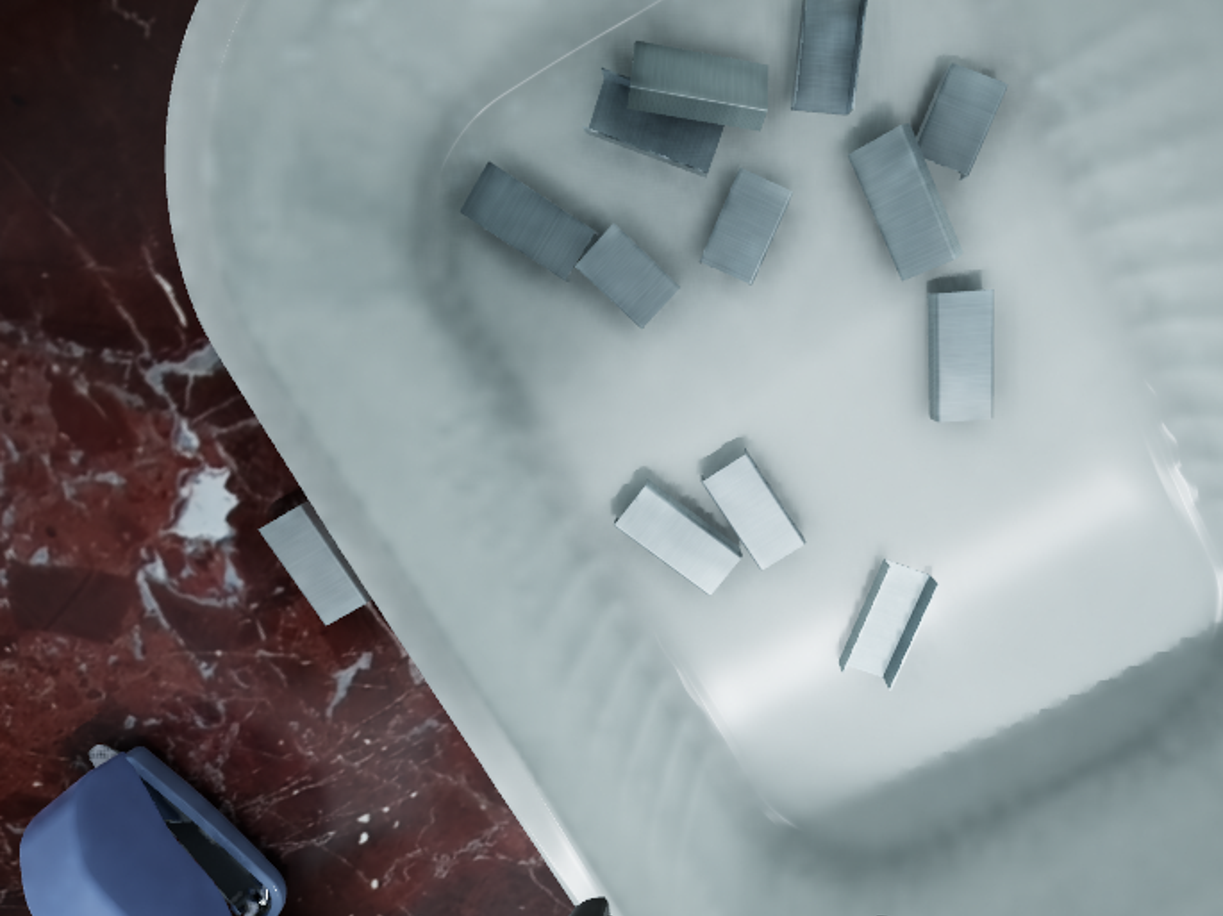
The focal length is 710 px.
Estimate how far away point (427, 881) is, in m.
0.197
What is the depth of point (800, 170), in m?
0.160
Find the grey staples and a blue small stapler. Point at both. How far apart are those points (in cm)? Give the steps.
Grey staples: pixel (882, 645), depth ≈ 17.9 cm
Blue small stapler: pixel (127, 838), depth ≈ 17.2 cm
Offset in the image plane ≈ 19.1 cm
Depth offset = 17.9 - 17.2 = 0.7 cm
Total distance = sqrt(offset in the image plane^2 + depth offset^2) = sqrt(19.1^2 + 0.7^2) = 19.1 cm
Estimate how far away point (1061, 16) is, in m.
0.138
